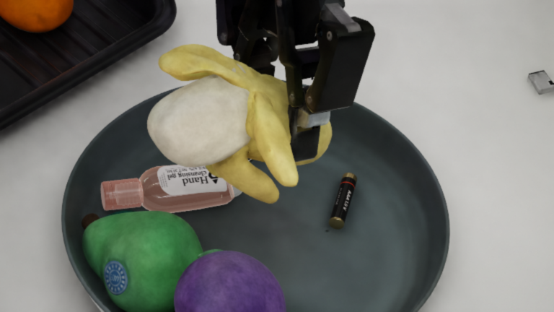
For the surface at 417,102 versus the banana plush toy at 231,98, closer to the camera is the banana plush toy at 231,98.
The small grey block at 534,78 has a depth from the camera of 1.58 m.
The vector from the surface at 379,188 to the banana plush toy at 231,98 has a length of 0.22 m.
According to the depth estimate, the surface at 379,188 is 1.50 m from the camera.
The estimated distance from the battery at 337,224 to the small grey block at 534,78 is 0.21 m.
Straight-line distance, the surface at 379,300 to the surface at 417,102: 0.19 m.
